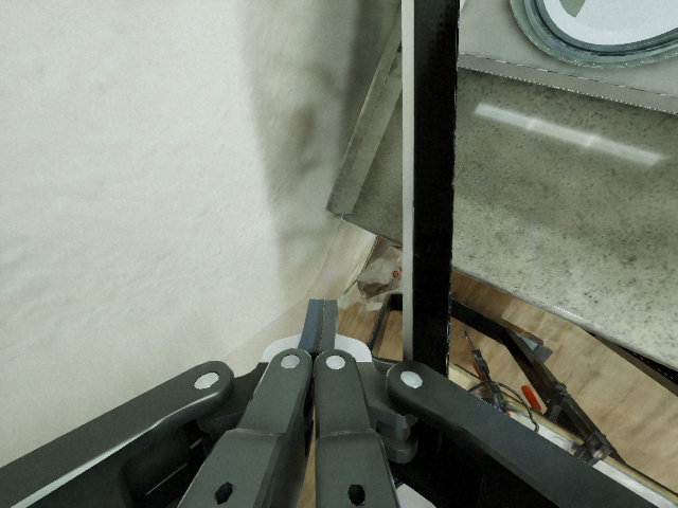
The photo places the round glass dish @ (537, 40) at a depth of 28.1 centimeters.
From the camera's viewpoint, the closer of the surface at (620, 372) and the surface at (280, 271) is the surface at (280, 271).
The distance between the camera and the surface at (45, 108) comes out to 8.0 centimeters.
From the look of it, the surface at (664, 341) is 33.3 centimeters from the camera.
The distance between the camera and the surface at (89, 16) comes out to 8.0 centimeters.
